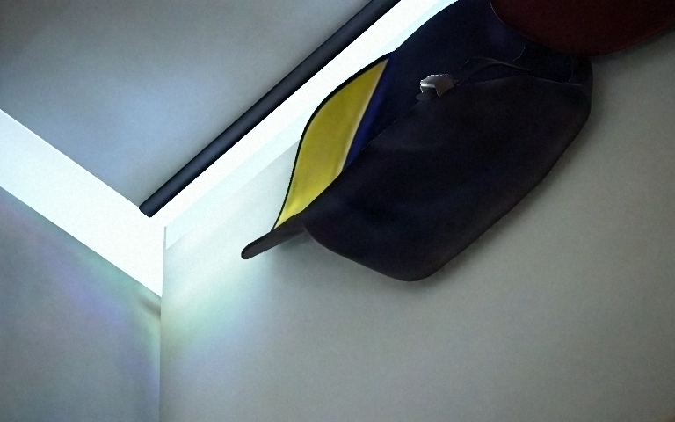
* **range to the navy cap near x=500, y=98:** 52.8cm
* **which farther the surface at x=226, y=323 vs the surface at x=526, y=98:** the surface at x=226, y=323
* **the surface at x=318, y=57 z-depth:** 71.6cm
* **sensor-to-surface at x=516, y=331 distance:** 48.7cm
